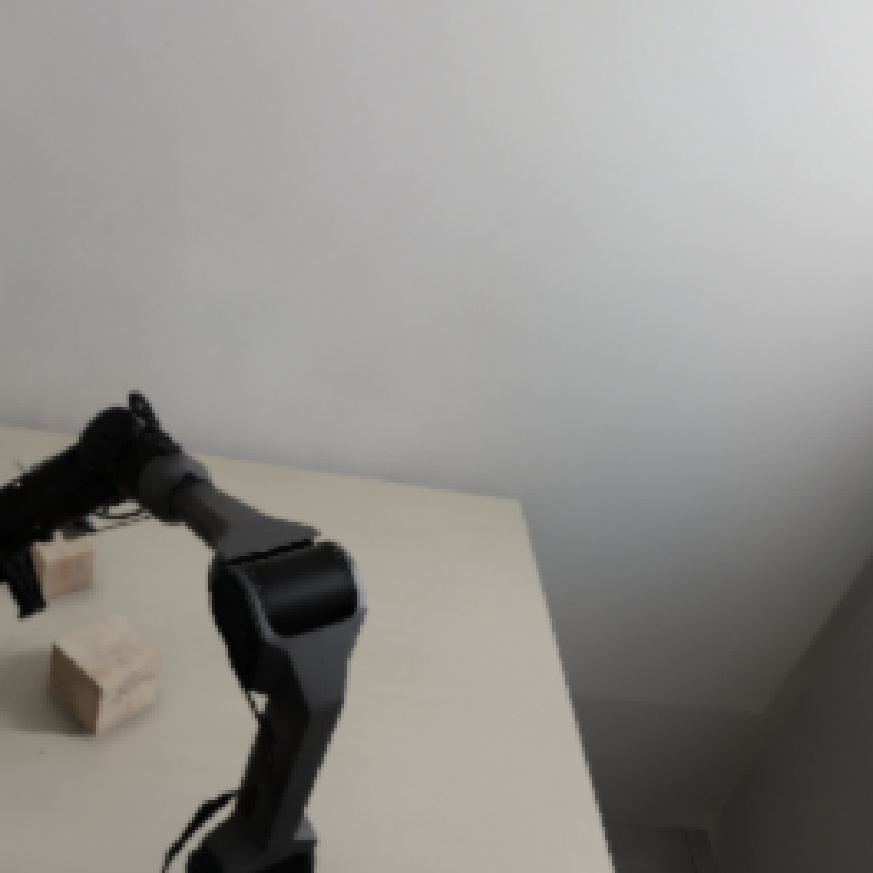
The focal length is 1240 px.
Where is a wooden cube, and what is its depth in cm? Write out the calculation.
Pixel: (100, 696)
Opposite edges: (63, 636), (145, 710)
Span in pixels = √((145 − 63)² + (710 − 636)²) = 110 px
Actual span ≈ 12.0 cm
Depth = focal length × actual span ÷ span in pixels = 1240 × 12.0 ÷ 110 = 135.3 cm
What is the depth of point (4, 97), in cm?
132.4
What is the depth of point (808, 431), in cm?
178.4
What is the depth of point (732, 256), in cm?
156.8
